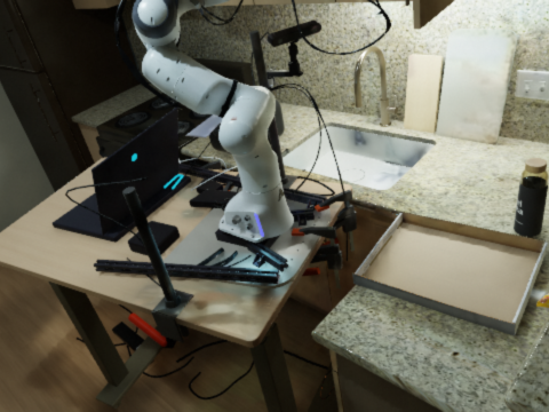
The estimated depth of the cutting board @ <475, 103> from the camera is 1.87m.
The cutting board @ <475, 103> and the wooden board @ <421, 108> sit about 0.22m from each other.
The picture puts the black bottle @ <538, 187> at a depth of 1.35m.
The camera is separated from the point at <400, 110> by 2.15m.
Relative to the camera, the point at <440, 329> sits at a depth of 1.22m.
